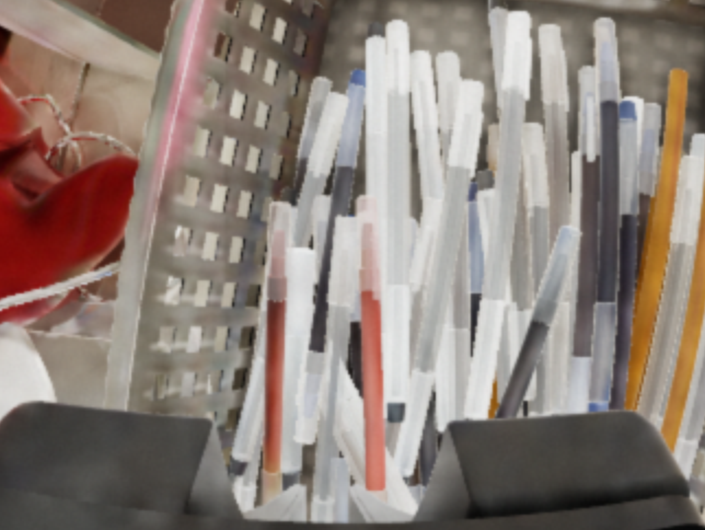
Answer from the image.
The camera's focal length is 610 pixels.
Question: Is the fingertip distance to the red pen at pixel (377, 423) shorter than 2 centimeters?
Answer: Nope.

Question: How much should the end effector move right or left, up or down, and forward or back to get to the translucent pen at pixel (513, 58)?
Answer: Right by 6.5 centimeters, then up by 9.5 centimeters, then forward by 10.2 centimeters.

Question: With respect to the gripper, is the dark pen at pixel (609, 244) located on the left or on the right?
Answer: Right.

Question: In the wrist camera, up or down from the end effector centerline, how far is the dark pen at pixel (609, 244)?
Answer: Up by 4.3 centimeters.

Question: Along the gripper's axis, how far is the dark pen at pixel (609, 244) ahead of the jaws?
Answer: 6.0 centimeters.

